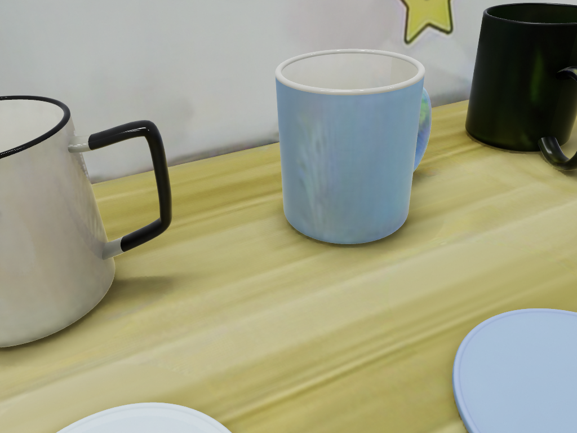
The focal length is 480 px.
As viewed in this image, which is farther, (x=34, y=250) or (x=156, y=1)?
(x=156, y=1)

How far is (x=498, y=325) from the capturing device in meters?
0.217

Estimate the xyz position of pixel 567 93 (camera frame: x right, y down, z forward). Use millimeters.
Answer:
(200, -88, 342)

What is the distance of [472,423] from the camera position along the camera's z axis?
17.6 centimetres

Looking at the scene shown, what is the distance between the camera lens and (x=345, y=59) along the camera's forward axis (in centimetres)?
29.4

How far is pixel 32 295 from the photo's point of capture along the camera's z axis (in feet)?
0.694

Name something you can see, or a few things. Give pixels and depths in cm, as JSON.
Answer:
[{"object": "black mug", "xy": [533, 110], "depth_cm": 34.8}, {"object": "blue mug", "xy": [376, 107], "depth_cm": 23.2}, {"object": "white mug", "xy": [67, 256], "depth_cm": 21.7}]

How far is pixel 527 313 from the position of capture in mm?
222

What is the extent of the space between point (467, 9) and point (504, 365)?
373mm

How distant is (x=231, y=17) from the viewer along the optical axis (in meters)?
0.353

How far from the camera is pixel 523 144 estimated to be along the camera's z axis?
0.363m

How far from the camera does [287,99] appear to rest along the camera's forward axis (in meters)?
0.248

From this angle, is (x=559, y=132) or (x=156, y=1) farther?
(x=559, y=132)

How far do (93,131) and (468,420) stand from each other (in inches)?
11.89

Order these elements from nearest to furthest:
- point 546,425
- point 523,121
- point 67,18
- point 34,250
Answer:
point 546,425 < point 34,250 < point 67,18 < point 523,121

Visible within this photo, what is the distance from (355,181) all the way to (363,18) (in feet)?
0.699

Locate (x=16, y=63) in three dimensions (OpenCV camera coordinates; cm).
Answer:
(-17.7, -9.9, 31.1)

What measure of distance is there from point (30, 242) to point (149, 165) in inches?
7.08
